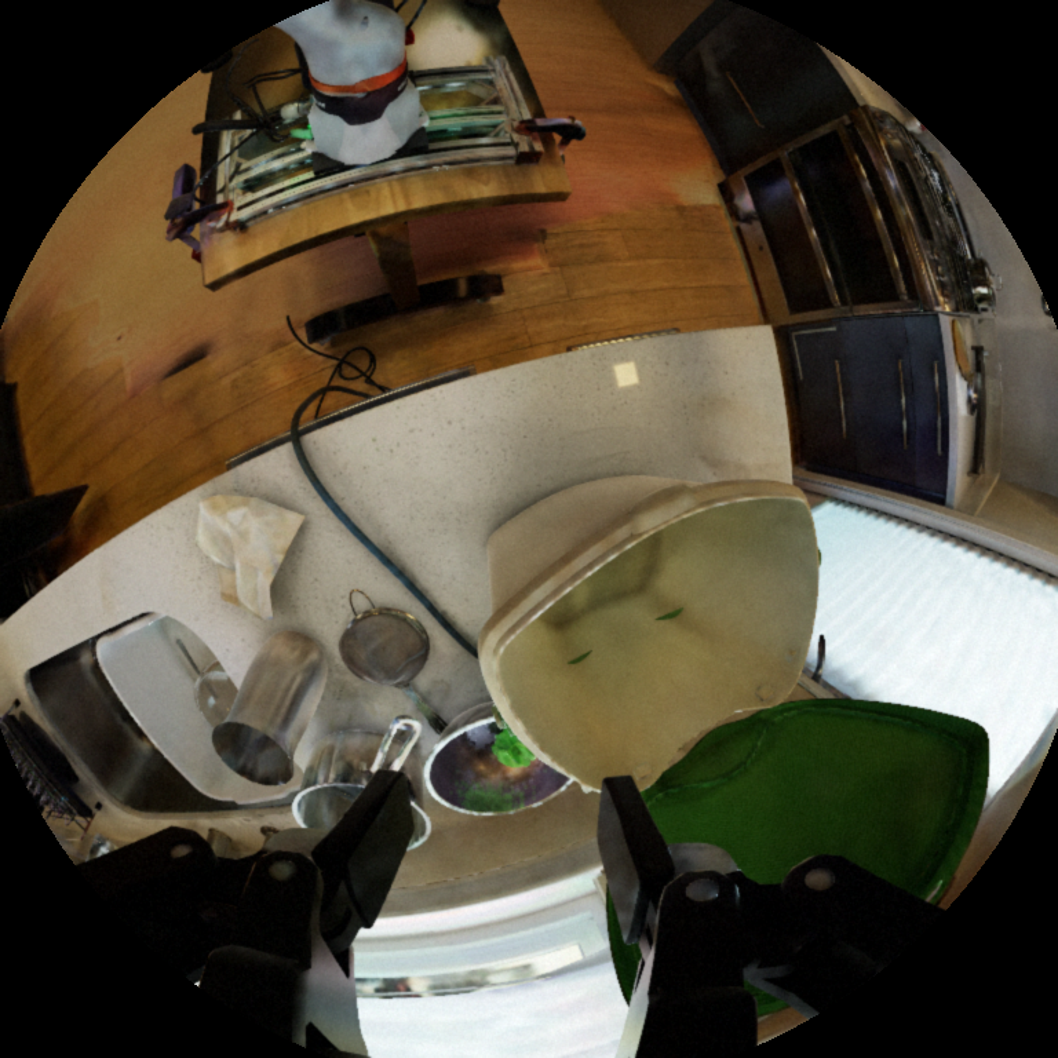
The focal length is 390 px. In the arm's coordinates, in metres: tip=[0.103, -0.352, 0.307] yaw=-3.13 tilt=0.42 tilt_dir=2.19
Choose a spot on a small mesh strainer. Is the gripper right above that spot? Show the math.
Small mesh strainer: pixel (368, 638)
Where the gripper would land: (443, 510)
Offset right in the image ≈ -0.088 m
Offset up in the image ≈ -0.119 m
Image right, in the arm's axes = (cos(yaw), sin(yaw)) = (cos(-3.13), sin(-3.13)) = (-1.000, -0.012)
Image up, in the arm's axes = (-sin(yaw), cos(yaw)) = (0.012, -1.000)
Move = offset right × image right + offset up × image up = -0.088 × (-1.000, -0.012) + (-0.119) × (0.012, -1.000) = (0.087, 0.120) m
Target = tip + move = (0.103, -0.352) + (0.087, 0.120) = (0.190, -0.232) m
Length of the move = √(0.087² + 0.120²) = 0.148 m
Lined up (within 0.02 m)? 0.148 ≥ 0.02, so no
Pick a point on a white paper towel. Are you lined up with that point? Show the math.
White paper towel: pixel (239, 542)
Where the gripper would land: (443, 510)
Offset right in the image ≈ -0.206 m
Offset up in the image ≈ -0.007 m
Image right, in the arm's axes = (cos(yaw), sin(yaw)) = (cos(-3.13), sin(-3.13)) = (-1.000, -0.012)
Image up, in the arm's axes = (-sin(yaw), cos(yaw)) = (0.012, -1.000)
Move = offset right × image right + offset up × image up = -0.206 × (-1.000, -0.012) + (-0.007) × (0.012, -1.000) = (0.206, 0.009) m
Target = tip + move = (0.103, -0.352) + (0.206, 0.009) = (0.309, -0.343) m
Length of the move = √(0.206² + 0.009²) = 0.206 m
Lined up (within 0.02 m)? 0.206 ≥ 0.02, so no
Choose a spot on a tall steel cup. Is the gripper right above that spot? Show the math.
Tall steel cup: pixel (277, 683)
Where the gripper would land: (443, 510)
Offset right in the image ≈ -0.173 m
Offset up in the image ≈ -0.128 m
Image right, in the arm's axes = (cos(yaw), sin(yaw)) = (cos(-3.13), sin(-3.13)) = (-1.000, -0.012)
Image up, in the arm's axes = (-sin(yaw), cos(yaw)) = (0.012, -1.000)
Move = offset right × image right + offset up × image up = -0.173 × (-1.000, -0.012) + (-0.128) × (0.012, -1.000) = (0.171, 0.130) m
Target = tip + move = (0.103, -0.352) + (0.171, 0.130) = (0.274, -0.222) m
Length of the move = √(0.171² + 0.130²) = 0.215 m
Lined up (within 0.02 m)? 0.215 ≥ 0.02, so no
